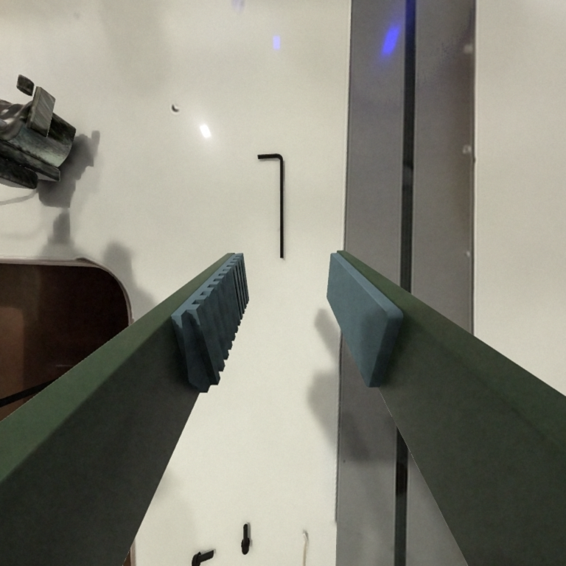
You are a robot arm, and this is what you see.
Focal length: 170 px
Need to know the nearer one: the black hex key seen at 281,237 or the surface at 455,363.
The surface at 455,363.
Estimate the camera's range to the surface at 150,369. Give it in m. A rough figure will do.
0.03 m.
Depth of the surface at 7,178 from the viewer? Give it in m. A rough figure will do.
0.18 m.
